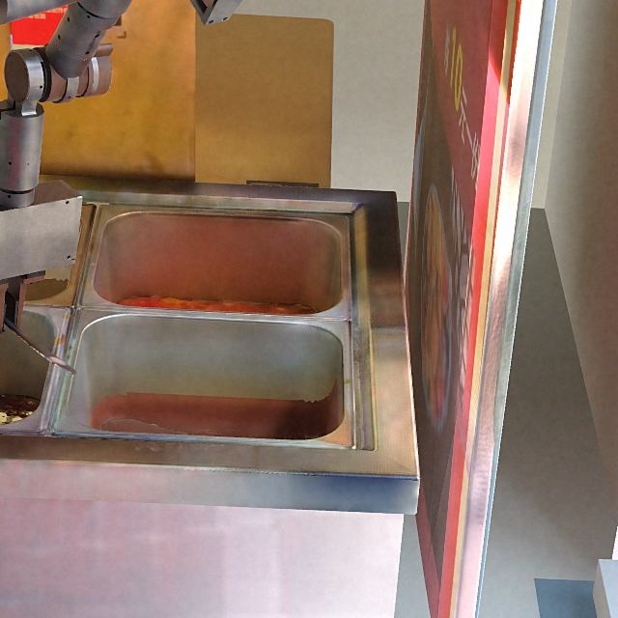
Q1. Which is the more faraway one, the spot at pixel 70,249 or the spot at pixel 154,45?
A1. The spot at pixel 154,45

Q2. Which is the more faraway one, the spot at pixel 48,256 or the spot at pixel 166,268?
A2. The spot at pixel 166,268

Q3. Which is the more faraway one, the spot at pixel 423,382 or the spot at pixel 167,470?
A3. The spot at pixel 423,382

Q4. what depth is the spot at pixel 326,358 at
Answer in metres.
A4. 2.18 m

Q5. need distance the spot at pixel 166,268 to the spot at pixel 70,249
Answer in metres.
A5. 0.44 m

